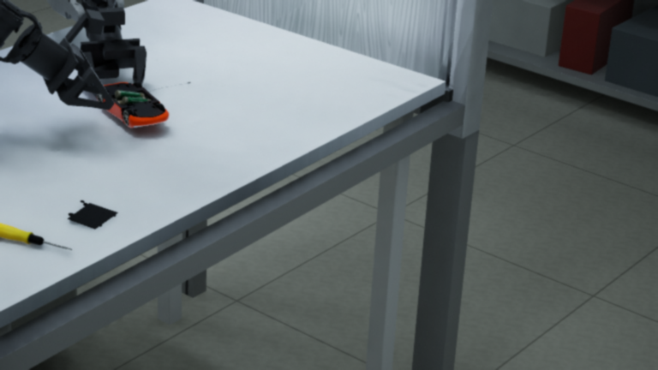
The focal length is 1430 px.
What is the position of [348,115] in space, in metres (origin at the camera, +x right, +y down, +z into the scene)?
(0.033, -0.119, 2.449)

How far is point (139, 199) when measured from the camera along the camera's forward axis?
83.78 inches

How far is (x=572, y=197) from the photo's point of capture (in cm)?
387.6

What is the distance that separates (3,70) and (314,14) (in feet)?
2.075

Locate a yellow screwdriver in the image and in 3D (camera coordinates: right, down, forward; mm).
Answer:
[9, 231], at (-444, 65, 1990)

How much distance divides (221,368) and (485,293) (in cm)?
70.3

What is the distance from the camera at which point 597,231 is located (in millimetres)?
3705

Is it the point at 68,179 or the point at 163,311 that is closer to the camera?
the point at 68,179

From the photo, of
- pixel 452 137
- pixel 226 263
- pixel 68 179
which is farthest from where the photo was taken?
pixel 226 263

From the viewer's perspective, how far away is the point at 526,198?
3.858 metres

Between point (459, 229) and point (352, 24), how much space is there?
1.473 feet

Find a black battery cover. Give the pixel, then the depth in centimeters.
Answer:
(84,217), 205.8 centimeters

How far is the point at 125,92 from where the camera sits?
2382 mm

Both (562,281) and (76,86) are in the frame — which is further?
(562,281)

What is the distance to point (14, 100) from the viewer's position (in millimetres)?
2433

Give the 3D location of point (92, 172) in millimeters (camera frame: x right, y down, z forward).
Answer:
(-363, -19, 2202)

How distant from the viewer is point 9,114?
7.813ft

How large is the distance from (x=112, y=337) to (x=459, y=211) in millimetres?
880

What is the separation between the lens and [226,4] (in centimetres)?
297.1
